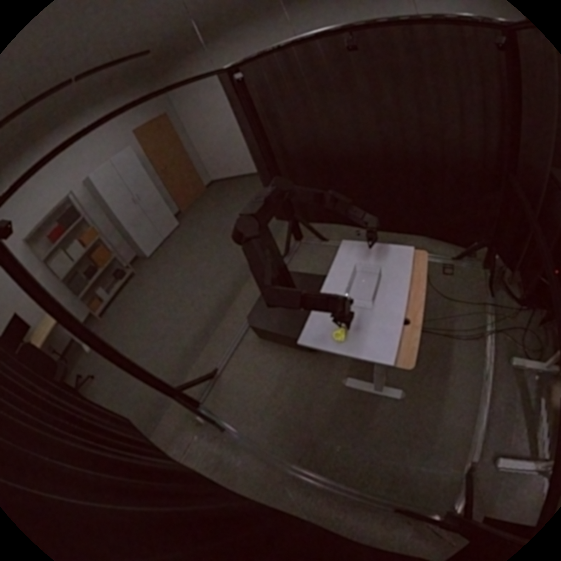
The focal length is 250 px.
Seen from the camera, the clear plastic bin at 361,292 lies at a depth of 1.23 metres.
Seen from the camera, the surface at 515,222 lies at a depth of 1.36 metres.
The direct distance between the clear plastic bin at 361,292 and the surface at 482,107 works out to 1.61 metres.
